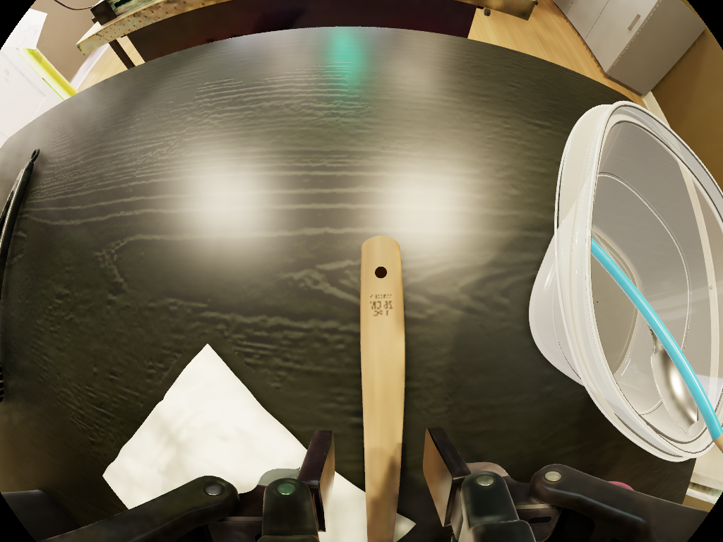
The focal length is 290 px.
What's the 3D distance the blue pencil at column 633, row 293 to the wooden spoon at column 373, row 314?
roughly 5.7 inches
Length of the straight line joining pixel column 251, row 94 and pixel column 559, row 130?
roughly 9.7 inches
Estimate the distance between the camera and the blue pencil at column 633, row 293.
roughly 4.2 inches
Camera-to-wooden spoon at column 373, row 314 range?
roughly 5.8 inches
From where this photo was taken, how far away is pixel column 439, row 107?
roughly 7.1 inches
